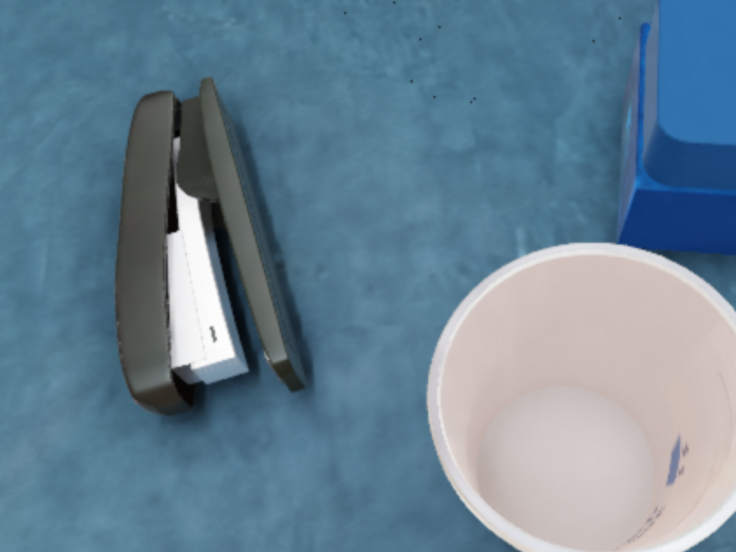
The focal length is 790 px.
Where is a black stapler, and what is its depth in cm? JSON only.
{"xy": [163, 332], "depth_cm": 25.0}
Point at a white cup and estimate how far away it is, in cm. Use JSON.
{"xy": [605, 420], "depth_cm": 25.0}
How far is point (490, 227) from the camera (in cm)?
28.7
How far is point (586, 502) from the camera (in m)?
0.242
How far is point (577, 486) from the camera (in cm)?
24.3
